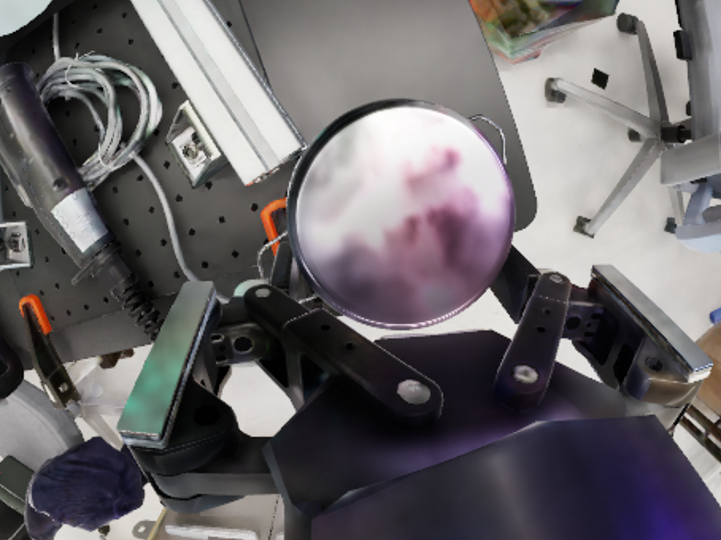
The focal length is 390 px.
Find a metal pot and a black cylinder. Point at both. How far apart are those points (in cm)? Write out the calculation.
Metal pot: at (377, 213), depth ≈ 13.1 cm
Black cylinder: at (38, 167), depth ≈ 20.8 cm
Gap in the image plane ≈ 22.2 cm
Depth gap = 20.8 - 13.1 = 7.7 cm
Distance = sqrt(gap in the image plane^2 + depth gap^2) = sqrt(22.2^2 + 7.7^2) = 23.5 cm
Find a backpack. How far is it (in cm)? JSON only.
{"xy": [7, 496], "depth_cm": 53.6}
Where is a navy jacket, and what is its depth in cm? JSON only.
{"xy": [102, 489], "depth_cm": 53.1}
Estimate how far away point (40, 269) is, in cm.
27.1
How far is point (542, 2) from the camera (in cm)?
54.2
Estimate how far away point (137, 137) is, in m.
0.227
